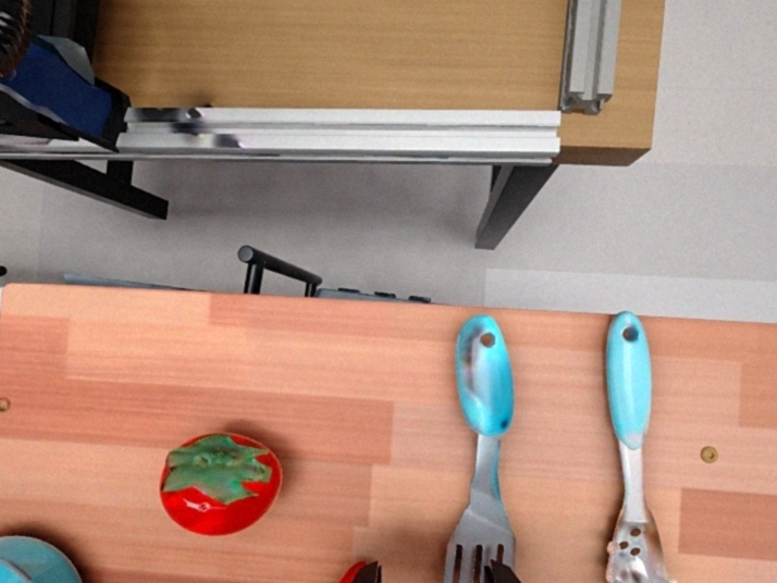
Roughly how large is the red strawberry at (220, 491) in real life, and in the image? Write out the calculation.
Actual size: about 3.8 cm
Opposite edges: (220, 433), (220, 535)
Size in pixels = 535 - 433 = 102 px
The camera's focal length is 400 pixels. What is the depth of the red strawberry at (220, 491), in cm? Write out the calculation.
Depth = focal length * actual size / size in pixels = 400 * 3.8 / 102 = 14.9 cm
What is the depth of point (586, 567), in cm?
18.2
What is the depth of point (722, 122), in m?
0.704
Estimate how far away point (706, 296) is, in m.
0.698
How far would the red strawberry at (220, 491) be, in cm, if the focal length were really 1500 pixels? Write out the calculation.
Depth = focal length * actual size / size in pixels = 1500 * 3.8 / 102 = 55.9 cm
